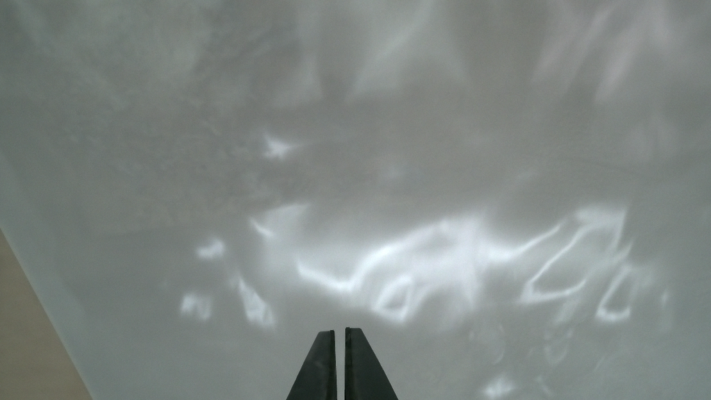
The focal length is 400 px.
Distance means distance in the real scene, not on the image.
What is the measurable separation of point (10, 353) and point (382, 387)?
15.6cm

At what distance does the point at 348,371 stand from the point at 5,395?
163 mm

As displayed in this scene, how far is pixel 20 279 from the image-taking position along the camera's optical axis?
136 mm

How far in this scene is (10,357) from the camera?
0.148m

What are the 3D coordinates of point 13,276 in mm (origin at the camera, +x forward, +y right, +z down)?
(136, -117, 26)

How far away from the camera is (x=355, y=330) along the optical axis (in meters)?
0.091

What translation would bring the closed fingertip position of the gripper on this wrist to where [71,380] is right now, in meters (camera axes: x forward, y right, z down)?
(0.057, -0.106, 0.034)

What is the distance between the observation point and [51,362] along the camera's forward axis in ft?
0.491

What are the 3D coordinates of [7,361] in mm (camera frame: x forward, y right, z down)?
(148, -131, 61)

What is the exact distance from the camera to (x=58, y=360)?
14.9cm

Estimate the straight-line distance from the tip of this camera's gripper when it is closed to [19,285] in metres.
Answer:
0.120

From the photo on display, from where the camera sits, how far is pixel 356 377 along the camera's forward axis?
72 mm

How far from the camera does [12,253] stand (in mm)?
133

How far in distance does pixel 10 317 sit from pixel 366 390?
0.477ft

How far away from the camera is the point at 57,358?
14.9 cm

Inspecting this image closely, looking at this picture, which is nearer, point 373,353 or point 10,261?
point 373,353

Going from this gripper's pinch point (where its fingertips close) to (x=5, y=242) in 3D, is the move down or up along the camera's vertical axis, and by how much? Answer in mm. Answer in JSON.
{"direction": "up", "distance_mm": 22}

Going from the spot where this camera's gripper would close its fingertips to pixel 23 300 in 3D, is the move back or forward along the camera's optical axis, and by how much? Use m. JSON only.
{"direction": "forward", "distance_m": 0.043}

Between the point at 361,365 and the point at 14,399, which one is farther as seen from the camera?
the point at 14,399

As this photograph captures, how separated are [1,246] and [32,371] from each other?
5.4 cm

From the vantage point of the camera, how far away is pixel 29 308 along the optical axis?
141 mm

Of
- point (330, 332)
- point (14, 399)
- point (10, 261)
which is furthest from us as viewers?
point (14, 399)

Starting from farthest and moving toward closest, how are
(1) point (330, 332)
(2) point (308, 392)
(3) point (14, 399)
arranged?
(3) point (14, 399) > (1) point (330, 332) > (2) point (308, 392)

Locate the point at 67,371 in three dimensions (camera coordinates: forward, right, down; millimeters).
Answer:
(152, -110, 66)

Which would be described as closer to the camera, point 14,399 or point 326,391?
point 326,391
